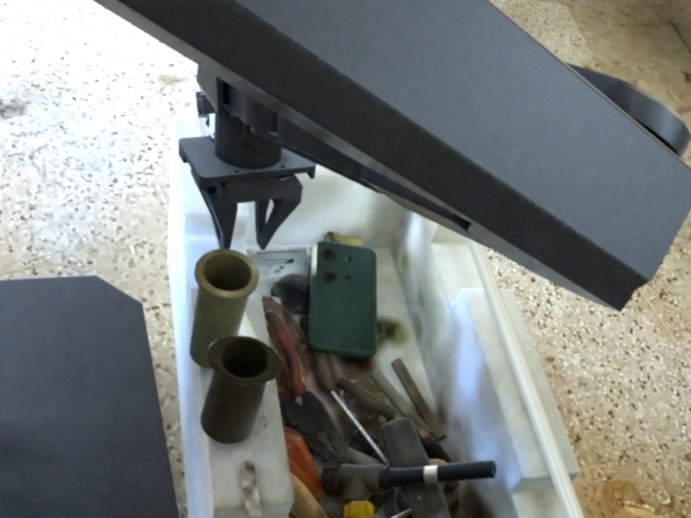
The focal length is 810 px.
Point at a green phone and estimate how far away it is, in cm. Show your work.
Position in the image: (343, 313)
Opposite edges: (310, 299), (376, 299)
Span in the image = 376 - 310 = 66 px
True span: about 8.4 cm
Distance = focal length * true span / span in the image = 810 * 8.4 / 66 = 103.1 cm
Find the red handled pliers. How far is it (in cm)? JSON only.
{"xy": [301, 416], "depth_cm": 90.1}
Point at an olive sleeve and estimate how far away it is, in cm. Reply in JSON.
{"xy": [219, 278], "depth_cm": 70.8}
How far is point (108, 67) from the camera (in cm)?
192.1
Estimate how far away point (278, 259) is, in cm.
103.6
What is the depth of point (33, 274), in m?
1.523
